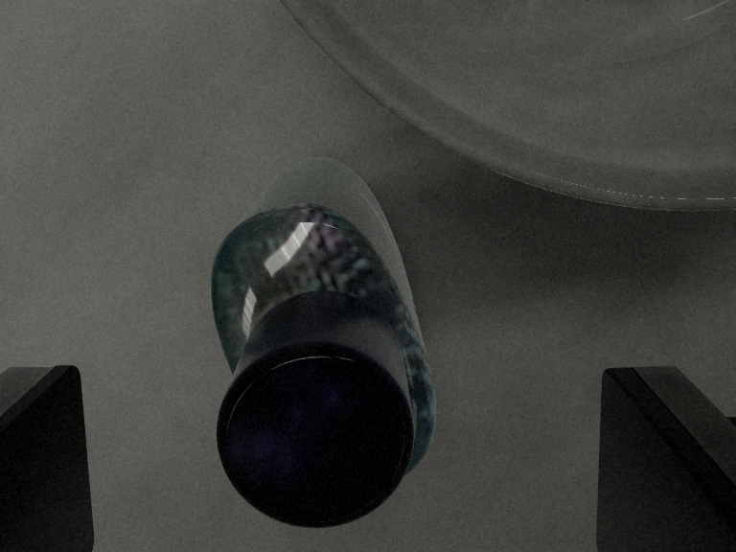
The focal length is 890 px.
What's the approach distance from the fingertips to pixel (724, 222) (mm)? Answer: Along the gripper's pointing direction, pixel (724, 222) lies ahead of the fingertips by 123 mm.
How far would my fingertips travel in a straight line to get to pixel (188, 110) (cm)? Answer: Pixel (188, 110) sits 13.1 cm from the gripper's fingertips.
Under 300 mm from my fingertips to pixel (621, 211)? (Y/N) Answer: Y
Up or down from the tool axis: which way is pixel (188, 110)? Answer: In the gripper's own frame, the vertical direction toward pixel (188, 110) is up.
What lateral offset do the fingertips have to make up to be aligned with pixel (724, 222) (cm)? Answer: The TCP must translate sideways to align with pixel (724, 222), by 9.0 cm right.
